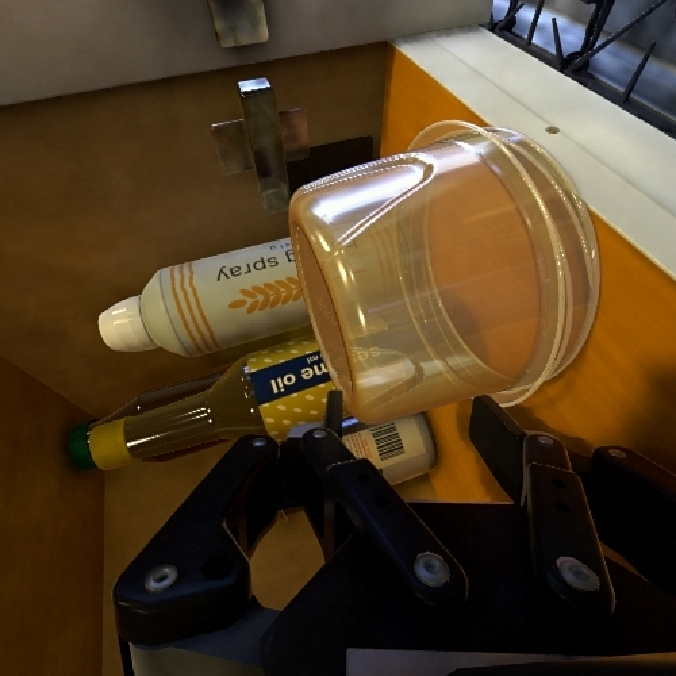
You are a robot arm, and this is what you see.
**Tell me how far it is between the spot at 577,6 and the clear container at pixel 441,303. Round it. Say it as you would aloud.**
eighty-nine centimetres

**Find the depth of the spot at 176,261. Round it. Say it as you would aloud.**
twenty-five centimetres

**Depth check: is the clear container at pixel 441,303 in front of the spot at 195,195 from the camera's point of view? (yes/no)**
yes

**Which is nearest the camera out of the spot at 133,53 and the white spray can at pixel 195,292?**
the spot at 133,53

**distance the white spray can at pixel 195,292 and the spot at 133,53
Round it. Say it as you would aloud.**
ten centimetres

